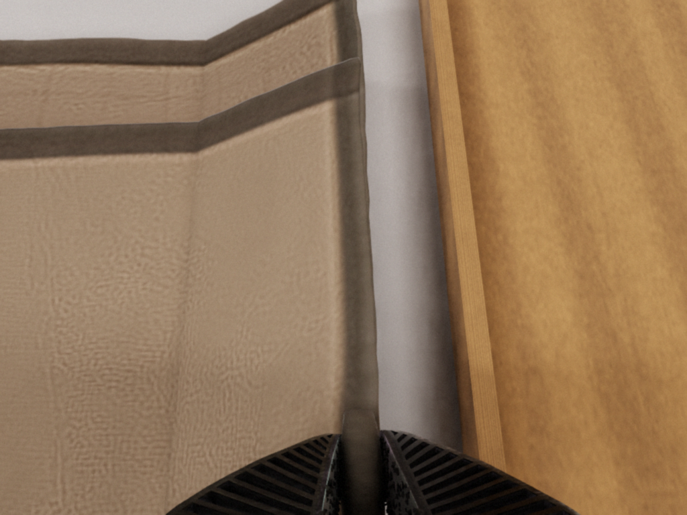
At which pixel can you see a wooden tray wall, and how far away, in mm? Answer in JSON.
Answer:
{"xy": [458, 202], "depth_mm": 208}

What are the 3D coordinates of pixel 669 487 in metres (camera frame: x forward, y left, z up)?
(0.183, -0.111, -0.079)

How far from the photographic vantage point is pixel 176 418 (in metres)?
0.192

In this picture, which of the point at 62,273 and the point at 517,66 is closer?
the point at 62,273

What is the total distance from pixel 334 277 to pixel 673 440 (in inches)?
5.23

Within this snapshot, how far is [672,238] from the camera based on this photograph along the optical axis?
22.0cm

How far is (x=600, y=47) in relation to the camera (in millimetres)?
260

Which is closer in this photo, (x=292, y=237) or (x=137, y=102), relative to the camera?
(x=292, y=237)

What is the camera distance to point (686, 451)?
187mm

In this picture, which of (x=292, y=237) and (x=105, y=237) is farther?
(x=105, y=237)

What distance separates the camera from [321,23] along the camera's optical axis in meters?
0.228

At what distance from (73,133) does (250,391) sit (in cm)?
15.3

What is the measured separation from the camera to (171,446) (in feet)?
0.620

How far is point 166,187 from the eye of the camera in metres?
0.234

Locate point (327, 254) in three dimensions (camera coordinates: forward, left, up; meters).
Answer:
(0.182, 0.005, 0.001)

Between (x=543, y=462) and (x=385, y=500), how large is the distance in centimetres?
8.6

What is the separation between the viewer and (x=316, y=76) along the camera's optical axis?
21.8 centimetres

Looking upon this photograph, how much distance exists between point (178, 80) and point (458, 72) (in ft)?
0.443
